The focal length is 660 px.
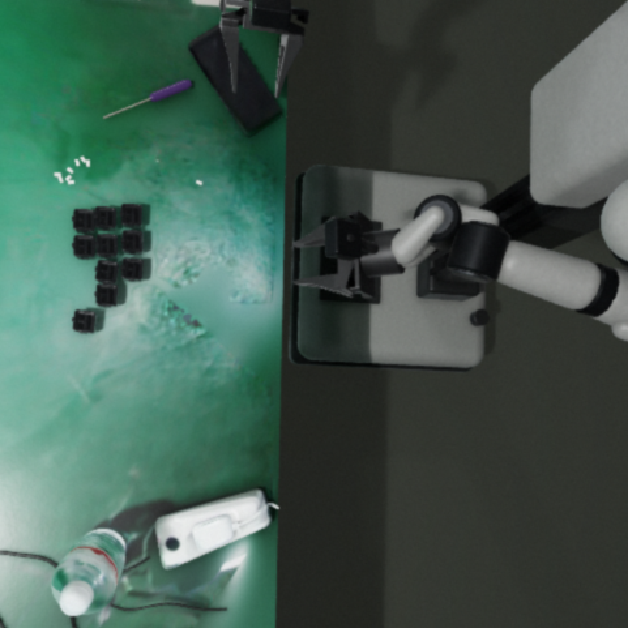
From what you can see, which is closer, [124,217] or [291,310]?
[124,217]

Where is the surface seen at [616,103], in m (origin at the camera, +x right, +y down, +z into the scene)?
(0.323, -0.222, 0.735)

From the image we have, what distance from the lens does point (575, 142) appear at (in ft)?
2.642

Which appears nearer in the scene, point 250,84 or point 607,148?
point 607,148

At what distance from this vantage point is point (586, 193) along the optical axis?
85.2 cm

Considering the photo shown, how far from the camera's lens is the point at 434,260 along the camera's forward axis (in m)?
1.544

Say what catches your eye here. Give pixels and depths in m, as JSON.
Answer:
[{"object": "white charger", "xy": [209, 529], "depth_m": 0.887}, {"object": "water bottle", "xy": [101, 558], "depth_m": 0.764}, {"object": "white elongated box", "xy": [178, 538], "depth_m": 0.891}]

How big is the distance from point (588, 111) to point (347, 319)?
858 mm

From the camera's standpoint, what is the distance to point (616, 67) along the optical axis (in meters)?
0.742

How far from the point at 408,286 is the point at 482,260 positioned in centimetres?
84.0

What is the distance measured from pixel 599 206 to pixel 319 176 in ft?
2.470

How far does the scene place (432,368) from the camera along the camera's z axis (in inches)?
67.09

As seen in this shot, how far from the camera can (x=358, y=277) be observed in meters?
0.832

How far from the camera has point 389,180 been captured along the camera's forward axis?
1.649m

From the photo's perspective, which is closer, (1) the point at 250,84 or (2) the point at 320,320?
(1) the point at 250,84

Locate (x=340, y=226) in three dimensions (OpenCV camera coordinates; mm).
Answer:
(30, -98, 770)

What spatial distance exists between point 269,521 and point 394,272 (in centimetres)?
39.5

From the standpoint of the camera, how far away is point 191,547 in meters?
0.893
